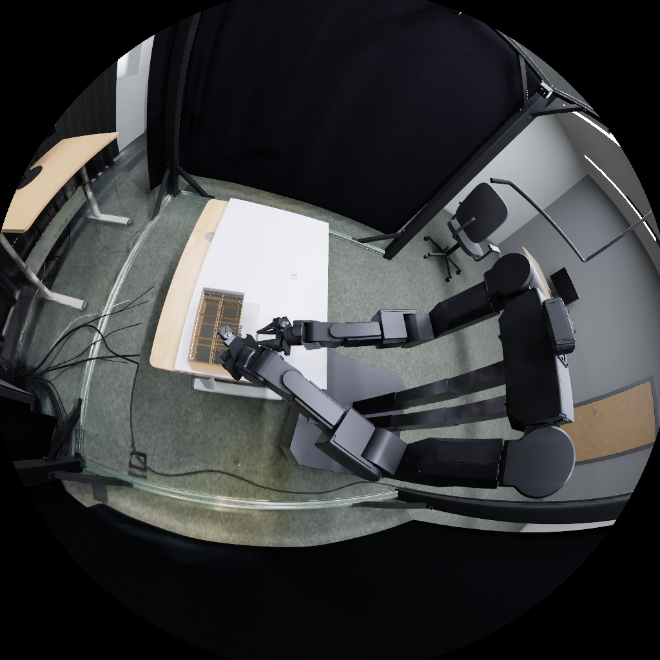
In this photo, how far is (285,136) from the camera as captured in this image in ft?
4.03

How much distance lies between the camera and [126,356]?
97.5cm

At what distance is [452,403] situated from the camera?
1.80m

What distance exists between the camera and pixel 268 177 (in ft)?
5.15

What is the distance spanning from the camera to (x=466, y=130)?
99.4cm

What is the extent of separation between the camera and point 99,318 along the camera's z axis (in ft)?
3.13

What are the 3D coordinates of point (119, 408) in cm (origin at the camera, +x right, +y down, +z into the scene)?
(-112.9, 42.0, 86.6)

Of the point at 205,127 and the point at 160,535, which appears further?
the point at 205,127

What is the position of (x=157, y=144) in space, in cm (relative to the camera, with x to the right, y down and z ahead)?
(-121.9, -131.0, 98.4)

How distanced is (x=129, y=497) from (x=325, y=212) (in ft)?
8.56

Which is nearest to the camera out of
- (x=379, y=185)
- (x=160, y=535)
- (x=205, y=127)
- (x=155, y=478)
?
(x=160, y=535)

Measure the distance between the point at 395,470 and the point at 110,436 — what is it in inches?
54.39

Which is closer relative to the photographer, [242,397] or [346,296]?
[242,397]

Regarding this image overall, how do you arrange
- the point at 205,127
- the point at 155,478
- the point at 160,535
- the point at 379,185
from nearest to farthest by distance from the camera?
1. the point at 160,535
2. the point at 155,478
3. the point at 205,127
4. the point at 379,185

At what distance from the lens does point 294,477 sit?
113.1 centimetres

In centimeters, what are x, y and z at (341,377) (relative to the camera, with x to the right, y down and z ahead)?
(5.9, 24.6, 121.2)

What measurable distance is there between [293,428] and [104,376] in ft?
3.68

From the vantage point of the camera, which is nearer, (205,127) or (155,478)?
(155,478)

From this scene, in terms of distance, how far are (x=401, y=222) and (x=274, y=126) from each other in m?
1.34

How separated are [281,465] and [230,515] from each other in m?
0.42

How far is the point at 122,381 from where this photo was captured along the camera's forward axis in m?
0.92

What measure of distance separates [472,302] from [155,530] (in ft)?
4.95

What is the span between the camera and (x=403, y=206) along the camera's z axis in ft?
5.78
